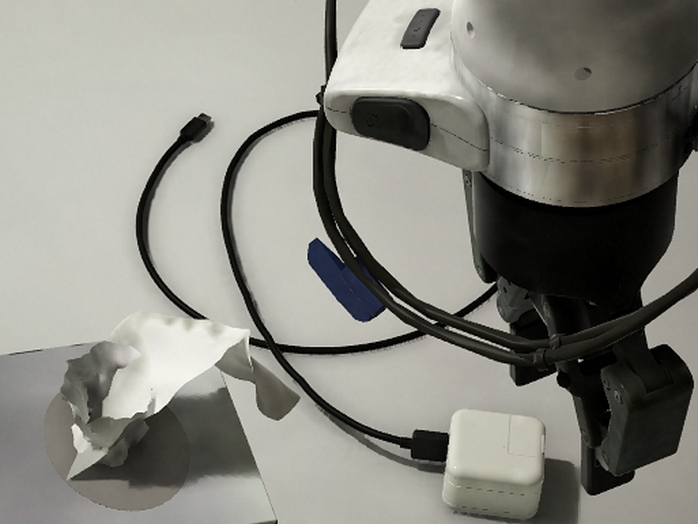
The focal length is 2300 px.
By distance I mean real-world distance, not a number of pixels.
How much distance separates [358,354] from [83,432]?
279mm

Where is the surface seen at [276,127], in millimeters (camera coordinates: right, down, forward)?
(-40, -75, 1284)

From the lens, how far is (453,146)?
0.81 m

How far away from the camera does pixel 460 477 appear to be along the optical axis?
1050mm

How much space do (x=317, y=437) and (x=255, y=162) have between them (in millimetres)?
216

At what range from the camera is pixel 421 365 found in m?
1.14

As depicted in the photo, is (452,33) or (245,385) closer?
(452,33)

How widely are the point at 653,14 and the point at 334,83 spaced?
128 millimetres

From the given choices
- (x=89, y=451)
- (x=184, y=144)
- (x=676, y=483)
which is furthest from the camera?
(x=184, y=144)

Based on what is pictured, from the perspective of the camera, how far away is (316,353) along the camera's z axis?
114.1 centimetres

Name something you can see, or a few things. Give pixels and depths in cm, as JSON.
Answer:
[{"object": "black cable", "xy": [335, 413], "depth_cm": 109.6}, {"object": "tissue", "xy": [123, 368], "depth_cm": 90.5}, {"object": "white power adapter", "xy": [487, 470], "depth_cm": 105.0}]

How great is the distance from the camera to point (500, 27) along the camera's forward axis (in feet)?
2.48

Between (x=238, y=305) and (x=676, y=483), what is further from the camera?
(x=238, y=305)

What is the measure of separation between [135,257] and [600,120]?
0.47 metres

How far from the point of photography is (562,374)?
813 mm

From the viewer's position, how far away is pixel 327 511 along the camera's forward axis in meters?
1.06

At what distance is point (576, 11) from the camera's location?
0.73 m

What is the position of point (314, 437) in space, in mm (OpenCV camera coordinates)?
(-16, 84, 1098)
